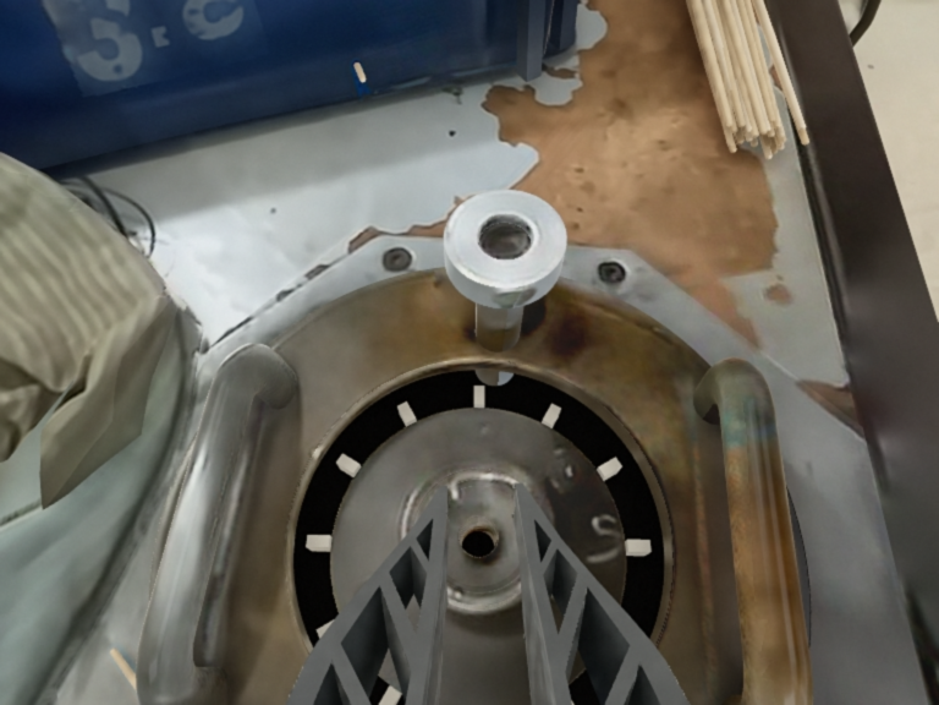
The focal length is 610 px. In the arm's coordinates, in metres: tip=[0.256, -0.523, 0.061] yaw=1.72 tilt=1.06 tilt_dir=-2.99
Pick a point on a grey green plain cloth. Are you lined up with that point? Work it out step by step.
Grey green plain cloth: at (78, 562)
Where the gripper would land, going straight down: (477, 575)
Offset right in the image ≈ -0.147 m
Offset up in the image ≈ 0.006 m
Image right, in the arm's axes = (cos(yaw), sin(yaw)) = (cos(1.72), sin(1.72)) = (-0.149, 0.989)
Image up, in the arm's axes = (-sin(yaw), cos(yaw)) = (-0.989, -0.149)
Move = offset right × image right + offset up × image up = -0.147 × (-0.149, 0.989) + 0.006 × (-0.989, -0.149) = (0.016, -0.146) m
Target = tip + move = (0.256, -0.523) + (0.016, -0.146) = (0.272, -0.669) m
Distance to move = √(0.016² + (-0.146)²) = 0.147 m
Lined up (within 0.02 m)? 0.147 ≥ 0.02, so no
